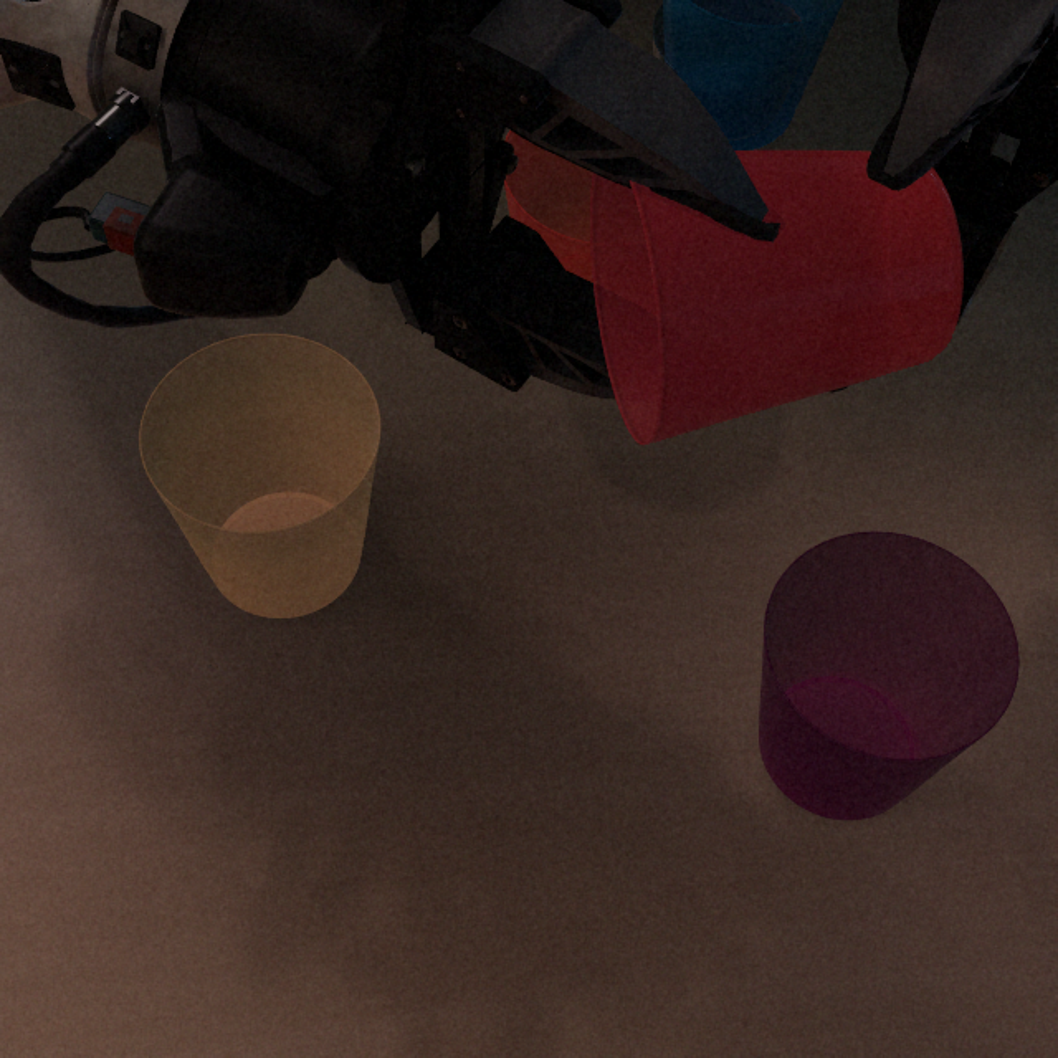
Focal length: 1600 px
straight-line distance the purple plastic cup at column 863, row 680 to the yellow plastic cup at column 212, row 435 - 245 mm.
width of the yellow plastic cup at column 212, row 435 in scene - 76 mm.
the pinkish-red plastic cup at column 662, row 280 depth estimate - 380 mm.
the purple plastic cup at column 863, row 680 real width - 91 mm.
